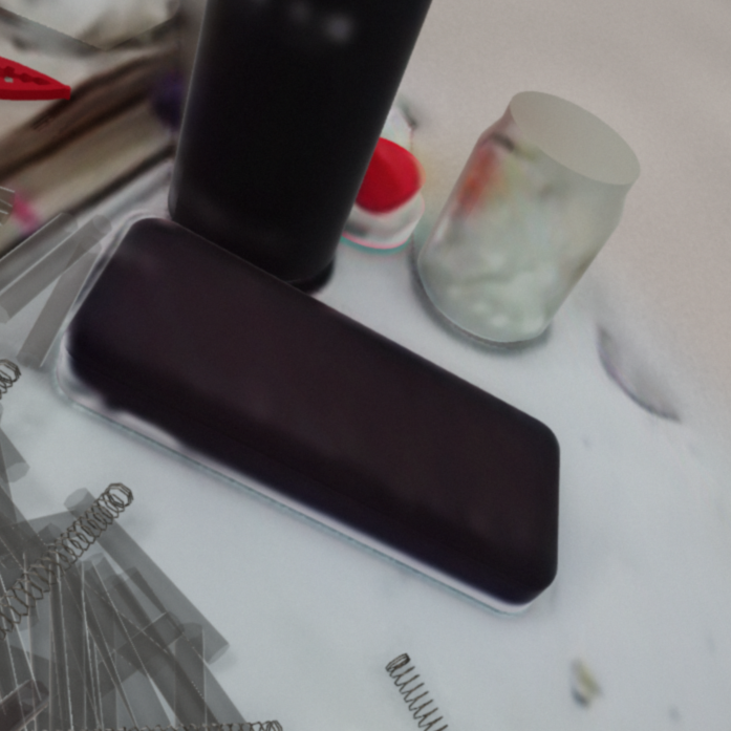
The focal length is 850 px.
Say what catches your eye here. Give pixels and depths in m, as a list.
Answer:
- jar (497,242): 0.313 m
- dark rounded slab (190,364): 0.252 m

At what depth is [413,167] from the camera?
0.359m

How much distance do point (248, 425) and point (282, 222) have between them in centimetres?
8.4

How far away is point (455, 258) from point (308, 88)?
0.306 feet

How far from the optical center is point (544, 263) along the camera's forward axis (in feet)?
1.027

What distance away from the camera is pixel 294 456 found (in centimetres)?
24.2

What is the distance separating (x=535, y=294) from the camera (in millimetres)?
324

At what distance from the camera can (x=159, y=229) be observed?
0.945ft

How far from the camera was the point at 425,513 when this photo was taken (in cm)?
24.5

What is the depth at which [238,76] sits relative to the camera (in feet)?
0.871

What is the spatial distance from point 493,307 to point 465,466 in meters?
0.086

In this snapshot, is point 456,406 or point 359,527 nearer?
point 359,527

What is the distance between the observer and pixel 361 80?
264 mm

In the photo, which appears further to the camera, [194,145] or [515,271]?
[515,271]

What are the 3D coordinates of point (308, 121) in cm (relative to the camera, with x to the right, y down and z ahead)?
(-1.7, -7.5, 27.0)

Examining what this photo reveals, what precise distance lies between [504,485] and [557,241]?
0.095m

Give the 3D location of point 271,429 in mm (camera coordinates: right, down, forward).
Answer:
(-27, 19, 246)

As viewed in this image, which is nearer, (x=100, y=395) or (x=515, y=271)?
(x=100, y=395)
